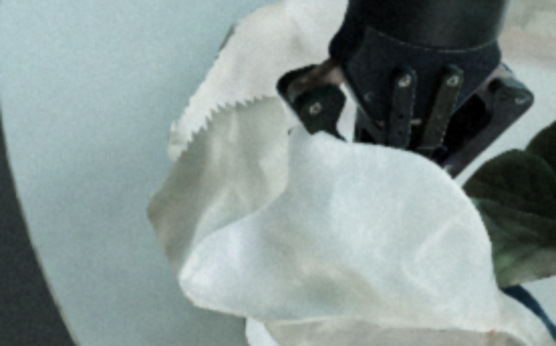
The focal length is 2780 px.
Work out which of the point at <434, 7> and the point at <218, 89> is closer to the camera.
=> Comparing the point at <434, 7> and the point at <218, 89>, the smaller distance from the camera belongs to the point at <434, 7>.
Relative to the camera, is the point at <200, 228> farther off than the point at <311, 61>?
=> No
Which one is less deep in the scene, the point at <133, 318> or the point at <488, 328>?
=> Between the point at <133, 318> and the point at <488, 328>, the one closer to the camera is the point at <488, 328>.
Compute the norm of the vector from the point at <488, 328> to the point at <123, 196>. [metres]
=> The point at <123, 196> lies at a distance from the point at <488, 328> of about 0.31 m.
